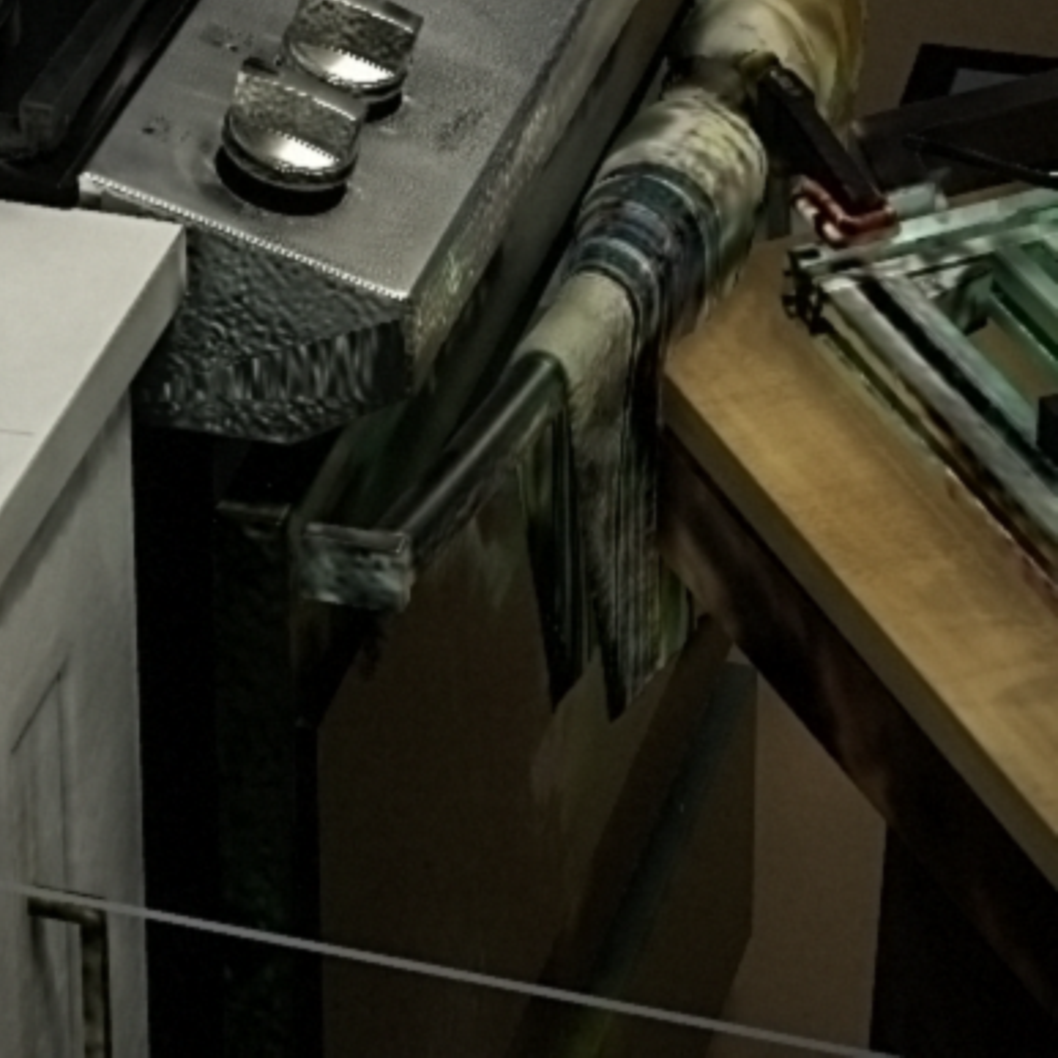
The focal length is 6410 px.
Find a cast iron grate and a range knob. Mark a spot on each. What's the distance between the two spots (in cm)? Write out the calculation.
Cast iron grate: pixel (102, 28), depth ≈ 245.5 cm
Range knob: pixel (280, 146), depth ≈ 240.5 cm
Difference in the image plane ≈ 7.9 cm
Depth difference = 245.5 − 240.5 = 5.0 cm
Straight-line distance = √(difference in the image plane² + depth difference²) = √(7.9² + 5.0²) = 9.3 cm
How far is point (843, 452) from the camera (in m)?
2.590
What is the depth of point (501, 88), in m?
2.509
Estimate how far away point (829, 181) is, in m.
2.672
